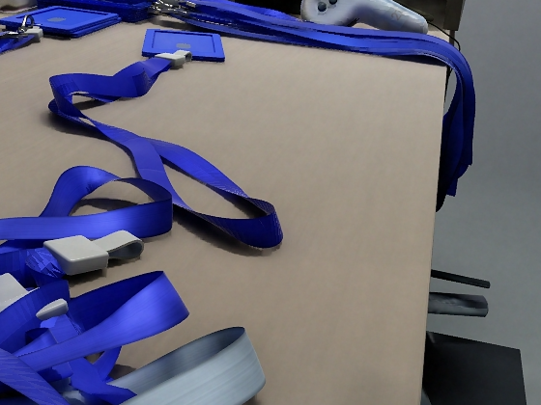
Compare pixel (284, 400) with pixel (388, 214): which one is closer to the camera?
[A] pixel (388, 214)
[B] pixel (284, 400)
[B]
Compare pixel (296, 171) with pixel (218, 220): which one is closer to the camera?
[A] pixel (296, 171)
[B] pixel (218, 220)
[B]
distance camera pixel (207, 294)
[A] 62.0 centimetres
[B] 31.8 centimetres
[B]
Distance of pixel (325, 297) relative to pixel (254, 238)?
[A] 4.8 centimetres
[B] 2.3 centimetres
[A]
